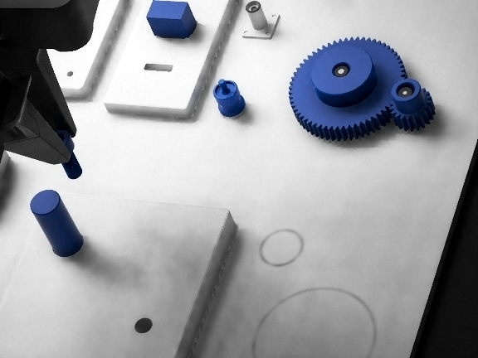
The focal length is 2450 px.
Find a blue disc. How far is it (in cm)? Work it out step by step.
Position in the image: (367, 88)
Endpoints: (292, 107), (405, 70)
Span in pixels = sqrt((405 - 292)^2 + (107 - 70)^2) = 119 px
Actual span: about 6.2 cm
Depth = focal length * actual span / span in pixels = 2450 * 6.2 / 119 = 127.6 cm
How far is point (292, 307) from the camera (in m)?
1.21
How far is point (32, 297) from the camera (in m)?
1.25
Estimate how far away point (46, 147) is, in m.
1.21
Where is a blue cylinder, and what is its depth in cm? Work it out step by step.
Position in the image: (58, 228)
Endpoints: (42, 231), (70, 215)
Span in pixels = sqrt((70 - 42)^2 + (231 - 215)^2) = 32 px
Actual span: about 1.6 cm
Depth = focal length * actual span / span in pixels = 2450 * 1.6 / 32 = 122.5 cm
